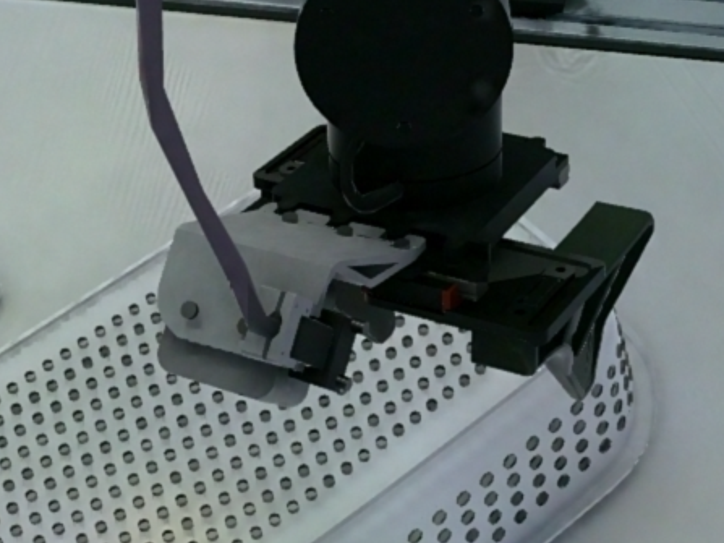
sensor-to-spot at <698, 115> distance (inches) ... 36.4
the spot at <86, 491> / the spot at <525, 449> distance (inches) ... 7.7
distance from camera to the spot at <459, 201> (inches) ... 20.1
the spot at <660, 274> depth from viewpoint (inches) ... 33.7
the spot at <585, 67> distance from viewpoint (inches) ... 37.4
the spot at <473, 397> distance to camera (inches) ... 27.9
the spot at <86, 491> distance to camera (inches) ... 27.1
